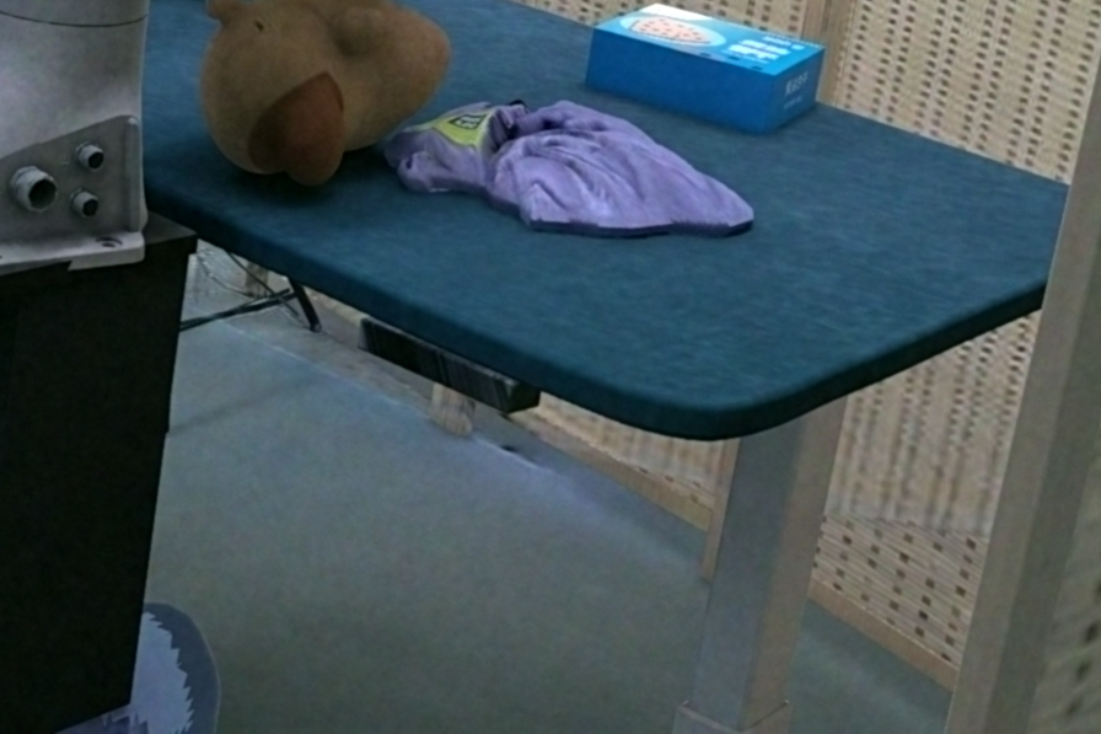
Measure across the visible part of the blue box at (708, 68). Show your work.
Real size ~ 20.5 cm
Endpoints: (592, 39), (815, 96)
Size in pixels = sqrt((815 - 592)**2 + (96 - 39)**2) = 230 px
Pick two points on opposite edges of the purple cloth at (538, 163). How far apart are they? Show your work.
Real size ~ 24.0 cm
Endpoints: (386, 148), (717, 181)
Size in pixels = sqrt((717 - 386)**2 + (181 - 148)**2) = 333 px
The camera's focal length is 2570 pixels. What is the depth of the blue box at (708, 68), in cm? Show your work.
Depth = focal length * real size / size in pixels = 2570 * 20.5 / 230 = 229.1 cm
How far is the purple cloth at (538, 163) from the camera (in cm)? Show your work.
Depth = focal length * real size / size in pixels = 2570 * 24.0 / 333 = 185.2 cm
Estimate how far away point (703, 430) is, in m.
1.520
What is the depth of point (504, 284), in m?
1.660
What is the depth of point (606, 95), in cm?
214.6
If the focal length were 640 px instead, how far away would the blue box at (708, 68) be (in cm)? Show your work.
Depth = focal length * real size / size in pixels = 640 * 20.5 / 230 = 57.0 cm
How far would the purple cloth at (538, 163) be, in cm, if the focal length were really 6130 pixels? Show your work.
Depth = focal length * real size / size in pixels = 6130 * 24.0 / 333 = 441.8 cm
